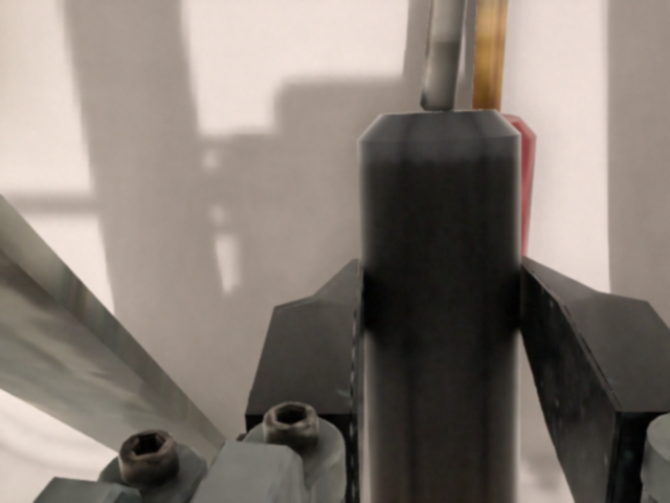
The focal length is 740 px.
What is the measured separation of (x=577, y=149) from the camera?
161 mm

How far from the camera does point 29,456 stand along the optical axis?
0.197 meters

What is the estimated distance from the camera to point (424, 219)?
0.374 ft

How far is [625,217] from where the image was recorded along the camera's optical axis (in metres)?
0.164

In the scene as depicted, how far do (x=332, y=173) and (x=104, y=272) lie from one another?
0.063m

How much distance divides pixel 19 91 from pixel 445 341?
0.382ft

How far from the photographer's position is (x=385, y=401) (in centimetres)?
12.4

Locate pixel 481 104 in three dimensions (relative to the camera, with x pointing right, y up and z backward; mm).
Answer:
(29, 30, -148)

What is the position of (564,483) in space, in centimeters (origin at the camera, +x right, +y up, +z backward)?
(5.7, -5.7, -18.2)

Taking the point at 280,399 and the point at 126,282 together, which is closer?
the point at 280,399

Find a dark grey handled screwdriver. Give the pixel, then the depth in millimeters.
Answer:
(446, 200), 113 millimeters

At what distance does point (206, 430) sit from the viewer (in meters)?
0.139

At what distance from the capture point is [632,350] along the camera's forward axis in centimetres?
8.7

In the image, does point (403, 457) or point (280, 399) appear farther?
point (403, 457)

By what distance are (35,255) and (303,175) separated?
0.360 ft

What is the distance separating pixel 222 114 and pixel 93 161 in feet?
0.110

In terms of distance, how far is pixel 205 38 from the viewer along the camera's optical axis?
0.162 m

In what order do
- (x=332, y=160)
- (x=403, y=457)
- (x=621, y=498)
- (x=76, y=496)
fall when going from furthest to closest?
(x=332, y=160) > (x=403, y=457) > (x=621, y=498) > (x=76, y=496)
